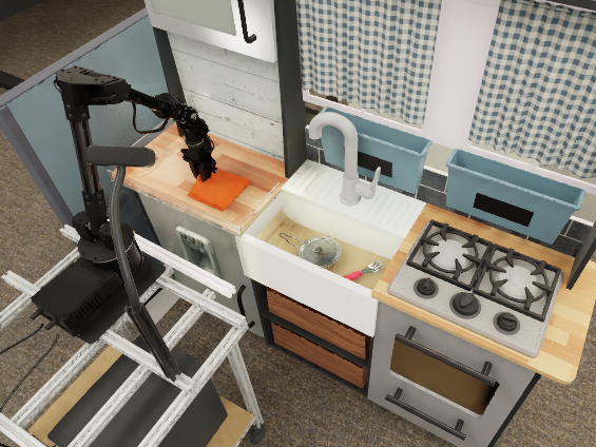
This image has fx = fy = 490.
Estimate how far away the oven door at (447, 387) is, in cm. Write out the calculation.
Actual span ≈ 31.2 cm
Edge pixels: (372, 353), (508, 415)
Span in pixels = √((508 − 372)² + (415 − 353)²) = 149 px
Depth = focal length × actual span ÷ span in pixels = 490 × 31.2 ÷ 149 = 102.6 cm
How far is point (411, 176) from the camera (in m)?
1.029
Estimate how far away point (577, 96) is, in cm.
77.2
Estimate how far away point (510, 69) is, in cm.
80.1
